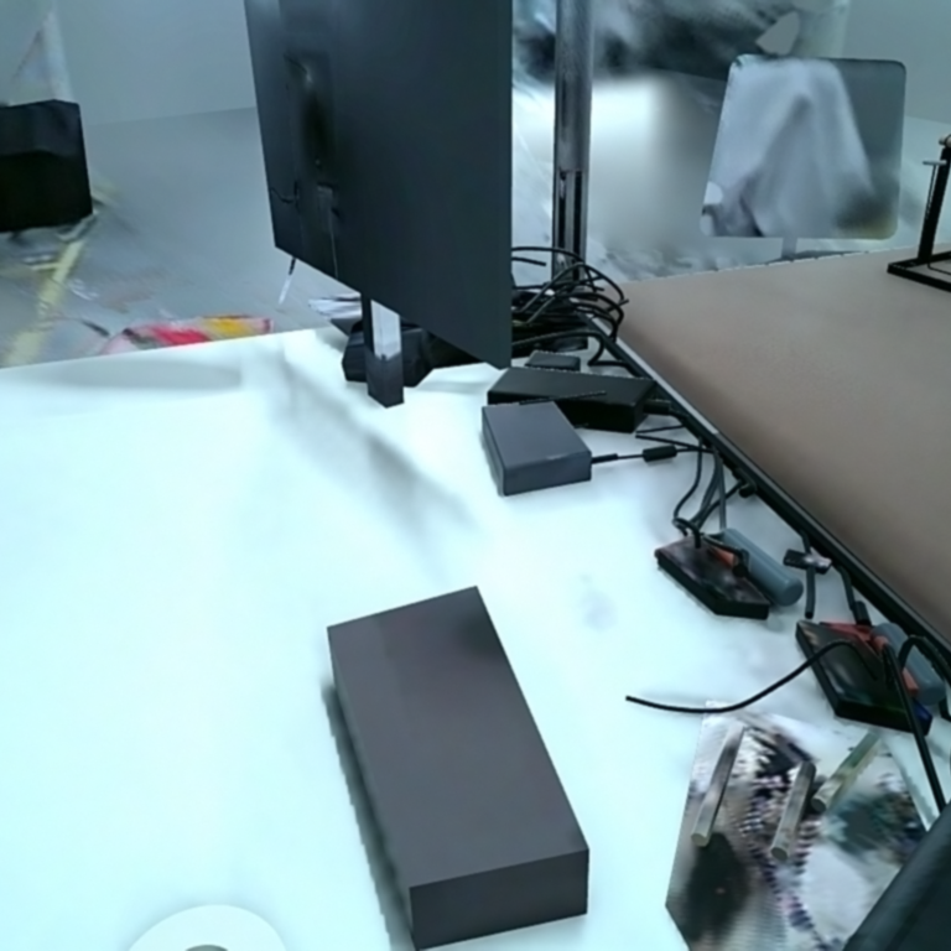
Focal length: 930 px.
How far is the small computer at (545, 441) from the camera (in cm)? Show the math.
Real size ≈ 9.2 cm
Edge pixels: (489, 452), (579, 435)
Size in the image = √((579 - 489)² + (452 - 435)²) = 92 px
Distance from the camera = focal length × real size / size in the image = 930 × 9.2 / 92 = 93.0 cm
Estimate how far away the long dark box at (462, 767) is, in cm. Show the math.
Real size ≈ 10.9 cm
Edge pixels: (369, 796), (544, 743)
Size in the image = √((544 - 369)² + (796 - 743)²) = 183 px
Distance from the camera = focal length × real size / size in the image = 930 × 10.9 / 183 = 55.4 cm
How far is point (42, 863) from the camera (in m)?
0.568
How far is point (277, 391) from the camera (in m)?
1.192
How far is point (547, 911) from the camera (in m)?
0.499
